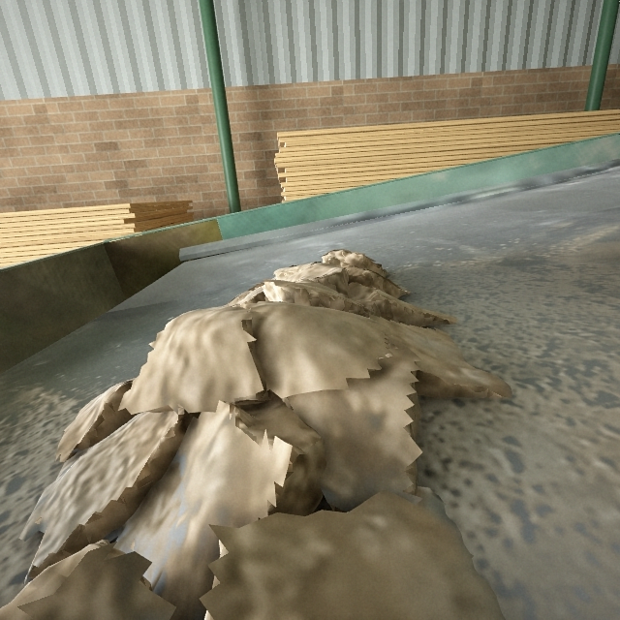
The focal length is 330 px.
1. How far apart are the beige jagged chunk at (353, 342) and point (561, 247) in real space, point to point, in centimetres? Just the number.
30.3
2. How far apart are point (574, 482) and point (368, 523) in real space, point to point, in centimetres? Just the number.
5.8
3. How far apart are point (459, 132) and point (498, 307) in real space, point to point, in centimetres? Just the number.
203.6
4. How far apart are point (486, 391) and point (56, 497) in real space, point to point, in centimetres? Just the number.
16.2
